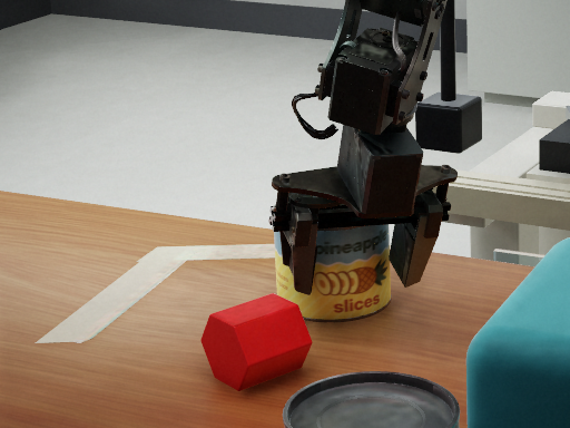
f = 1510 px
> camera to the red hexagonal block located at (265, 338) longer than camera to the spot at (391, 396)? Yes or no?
Yes.
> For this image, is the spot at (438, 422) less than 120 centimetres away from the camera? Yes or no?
Yes.
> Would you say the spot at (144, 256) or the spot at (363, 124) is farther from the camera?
spot at (144, 256)
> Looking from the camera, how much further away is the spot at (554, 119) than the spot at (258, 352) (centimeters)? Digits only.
44.7
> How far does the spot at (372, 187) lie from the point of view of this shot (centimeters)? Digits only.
76.1
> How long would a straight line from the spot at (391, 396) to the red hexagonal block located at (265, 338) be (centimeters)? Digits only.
19.1
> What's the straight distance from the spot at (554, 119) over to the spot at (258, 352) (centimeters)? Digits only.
52.2
